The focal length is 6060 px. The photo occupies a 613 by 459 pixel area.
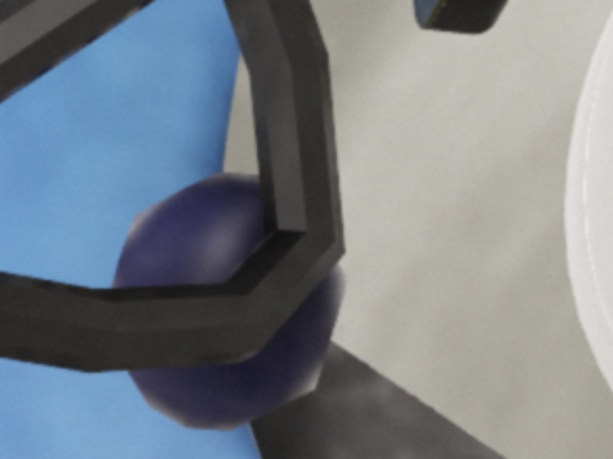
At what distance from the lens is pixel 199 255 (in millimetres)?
384

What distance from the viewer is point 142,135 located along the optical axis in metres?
0.530

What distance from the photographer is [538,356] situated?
70.7 centimetres

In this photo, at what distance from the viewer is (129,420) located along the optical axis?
517mm

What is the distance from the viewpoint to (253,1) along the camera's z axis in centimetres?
38.2

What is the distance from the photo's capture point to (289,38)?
38.2 centimetres

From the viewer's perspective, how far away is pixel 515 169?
0.717 m

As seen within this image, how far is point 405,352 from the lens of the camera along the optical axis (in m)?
0.702

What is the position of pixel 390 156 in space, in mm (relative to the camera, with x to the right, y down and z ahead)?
(10, -9, 713)

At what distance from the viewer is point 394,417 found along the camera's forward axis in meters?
0.547

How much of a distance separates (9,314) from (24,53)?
0.021m

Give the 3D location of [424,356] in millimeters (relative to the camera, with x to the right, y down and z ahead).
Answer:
(14, 15, 703)

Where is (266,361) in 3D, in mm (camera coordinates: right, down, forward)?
(-3, 8, 385)
